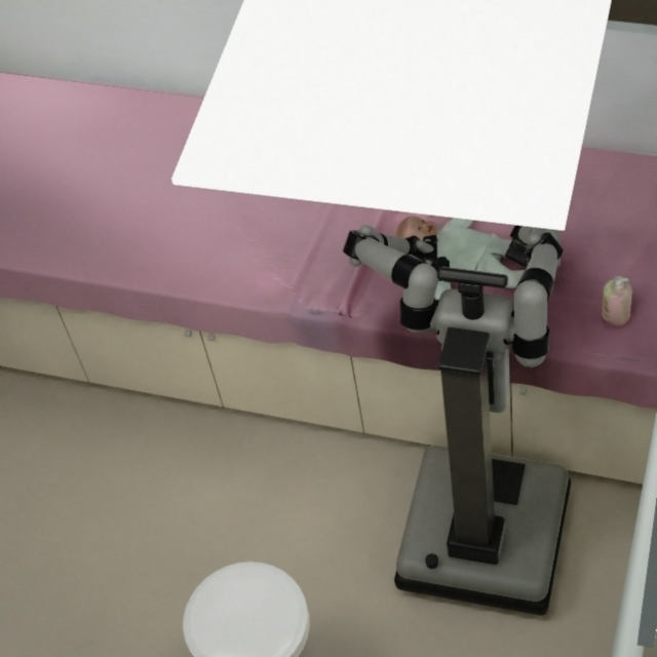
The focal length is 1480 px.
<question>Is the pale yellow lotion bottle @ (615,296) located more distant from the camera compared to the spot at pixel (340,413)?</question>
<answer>No.</answer>
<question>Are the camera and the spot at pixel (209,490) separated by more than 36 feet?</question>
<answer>No.</answer>
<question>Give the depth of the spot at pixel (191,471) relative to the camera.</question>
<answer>Around 16.7 feet.</answer>
